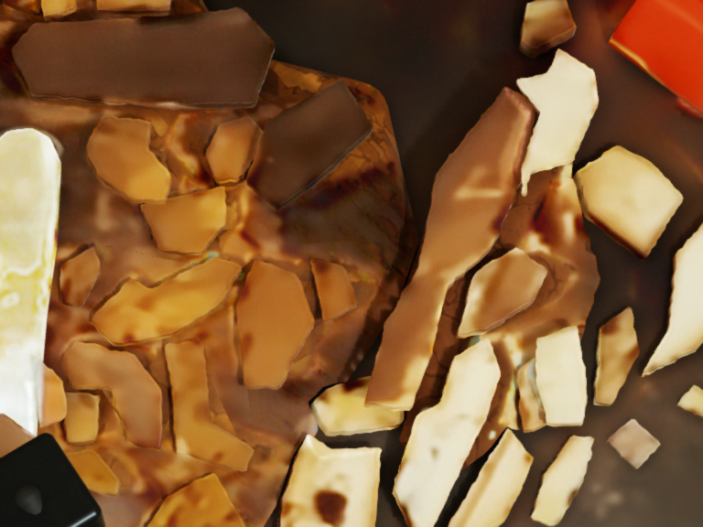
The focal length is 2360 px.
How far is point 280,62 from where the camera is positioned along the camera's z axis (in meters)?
1.23

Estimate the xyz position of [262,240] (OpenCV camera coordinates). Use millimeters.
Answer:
(-44, -11, 1163)

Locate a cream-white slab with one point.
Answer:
(462, 403)

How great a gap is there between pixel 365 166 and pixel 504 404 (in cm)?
14.0

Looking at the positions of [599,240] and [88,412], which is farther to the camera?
[599,240]

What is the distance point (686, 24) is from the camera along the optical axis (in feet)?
3.91

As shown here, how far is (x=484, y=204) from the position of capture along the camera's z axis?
3.886ft

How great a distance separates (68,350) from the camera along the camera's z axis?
1.13 metres

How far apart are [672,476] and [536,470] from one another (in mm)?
68

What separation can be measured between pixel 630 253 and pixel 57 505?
42.7cm

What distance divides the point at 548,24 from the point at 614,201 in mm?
102

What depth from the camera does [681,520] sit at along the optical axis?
3.845 feet

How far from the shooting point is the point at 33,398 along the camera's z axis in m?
1.13

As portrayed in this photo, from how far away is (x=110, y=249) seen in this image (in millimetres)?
1147

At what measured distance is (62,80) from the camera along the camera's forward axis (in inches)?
45.79

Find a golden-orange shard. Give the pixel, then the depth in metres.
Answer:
(158,309), 1.146 metres

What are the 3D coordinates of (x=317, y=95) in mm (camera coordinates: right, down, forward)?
(-17, -83, 1165)
